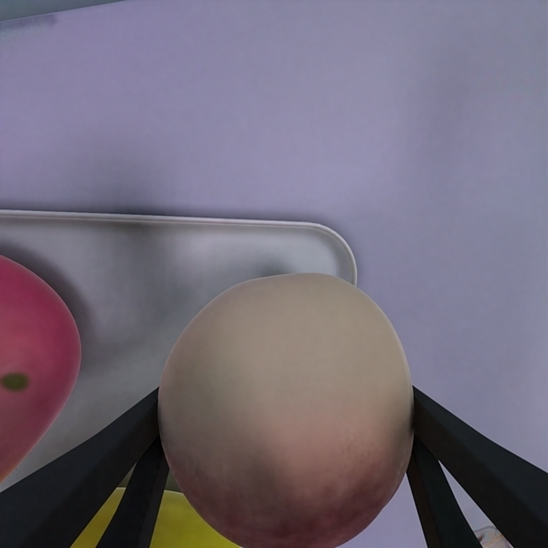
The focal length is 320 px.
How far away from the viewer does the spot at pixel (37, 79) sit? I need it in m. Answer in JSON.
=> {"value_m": 0.130}
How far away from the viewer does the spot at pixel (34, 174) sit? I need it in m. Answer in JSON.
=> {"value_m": 0.136}
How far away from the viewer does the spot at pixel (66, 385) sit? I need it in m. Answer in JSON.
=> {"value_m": 0.107}
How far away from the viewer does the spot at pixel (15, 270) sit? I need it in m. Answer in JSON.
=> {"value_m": 0.108}
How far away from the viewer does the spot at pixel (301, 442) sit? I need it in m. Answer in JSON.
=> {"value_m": 0.067}
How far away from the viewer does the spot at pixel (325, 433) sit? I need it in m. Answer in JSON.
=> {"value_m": 0.068}
